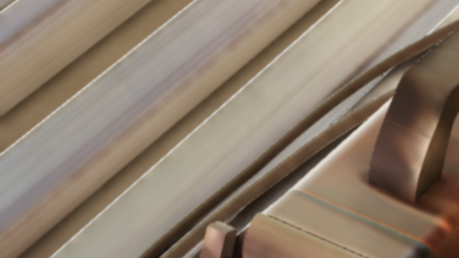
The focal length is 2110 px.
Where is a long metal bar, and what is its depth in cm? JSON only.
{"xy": [48, 150], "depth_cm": 125.9}
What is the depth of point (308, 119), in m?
1.231
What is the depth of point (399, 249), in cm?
90.6
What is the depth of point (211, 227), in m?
0.933
